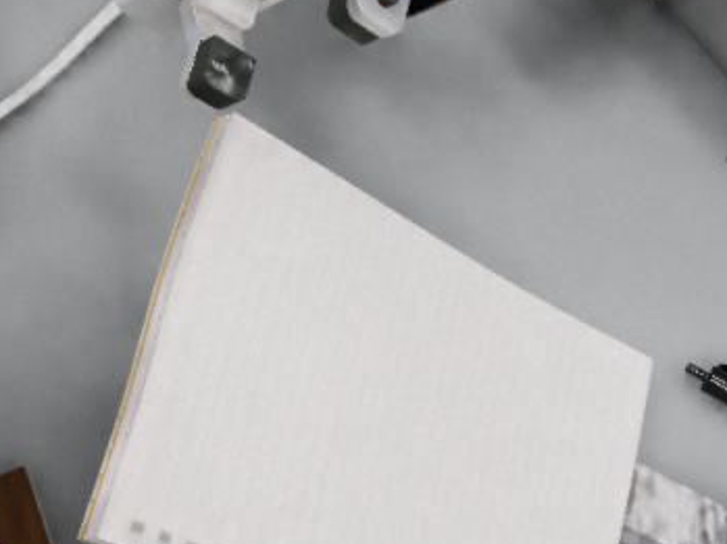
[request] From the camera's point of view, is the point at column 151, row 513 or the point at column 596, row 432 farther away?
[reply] the point at column 596, row 432
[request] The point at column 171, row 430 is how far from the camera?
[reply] 17.4 inches
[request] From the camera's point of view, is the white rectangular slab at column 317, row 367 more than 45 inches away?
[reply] no
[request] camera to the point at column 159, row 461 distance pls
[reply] 17.3 inches
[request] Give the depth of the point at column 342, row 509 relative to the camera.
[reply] 18.6 inches
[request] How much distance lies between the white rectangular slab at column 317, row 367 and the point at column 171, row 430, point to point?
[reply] 2.1 inches
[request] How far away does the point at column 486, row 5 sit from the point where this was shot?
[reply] 27.5 inches
